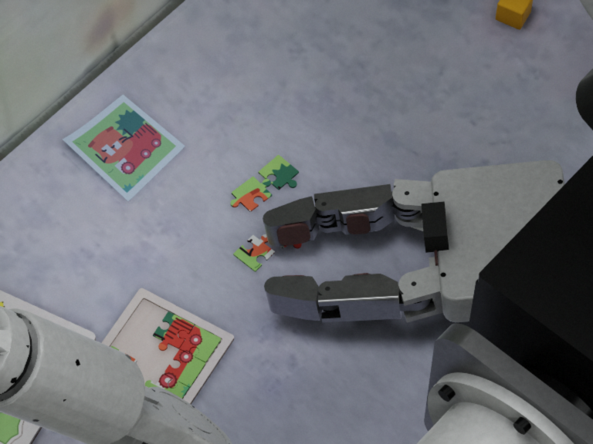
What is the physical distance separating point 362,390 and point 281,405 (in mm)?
79

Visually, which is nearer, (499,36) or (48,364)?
(48,364)

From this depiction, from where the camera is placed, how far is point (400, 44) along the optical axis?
2082 mm

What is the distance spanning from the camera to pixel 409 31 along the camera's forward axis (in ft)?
6.857

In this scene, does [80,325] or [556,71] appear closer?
[80,325]

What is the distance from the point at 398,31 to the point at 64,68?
0.354 meters

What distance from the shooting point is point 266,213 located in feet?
6.270

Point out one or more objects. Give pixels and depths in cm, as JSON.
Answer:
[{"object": "wooden puzzle board", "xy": [144, 307], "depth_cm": 191.8}, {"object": "picture card", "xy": [130, 161], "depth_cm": 200.5}]

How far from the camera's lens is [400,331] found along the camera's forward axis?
6.260ft

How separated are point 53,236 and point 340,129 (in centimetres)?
31.4

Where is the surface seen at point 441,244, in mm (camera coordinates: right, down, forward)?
(136, 21, 1847)

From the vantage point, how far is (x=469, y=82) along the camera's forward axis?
6.749 feet

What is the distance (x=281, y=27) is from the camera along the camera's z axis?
6.866 ft

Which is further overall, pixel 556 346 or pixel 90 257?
pixel 90 257

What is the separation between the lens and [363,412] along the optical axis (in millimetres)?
1864

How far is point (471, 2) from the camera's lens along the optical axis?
6.923 feet

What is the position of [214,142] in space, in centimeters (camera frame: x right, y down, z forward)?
(-8.4, -8.2, 201.9)

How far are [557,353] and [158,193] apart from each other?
79.3cm
